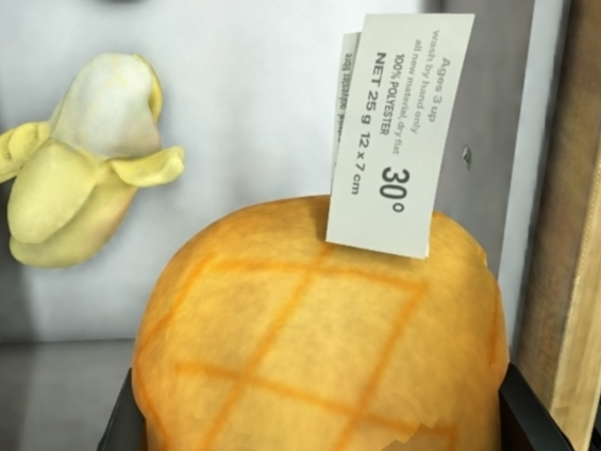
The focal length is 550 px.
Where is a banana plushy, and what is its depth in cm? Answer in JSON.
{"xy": [62, 173], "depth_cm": 24.1}
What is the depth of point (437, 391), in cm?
10.0
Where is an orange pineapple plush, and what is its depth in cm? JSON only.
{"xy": [264, 424], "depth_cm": 9.2}
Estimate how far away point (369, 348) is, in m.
0.100
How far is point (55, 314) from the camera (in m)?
0.336
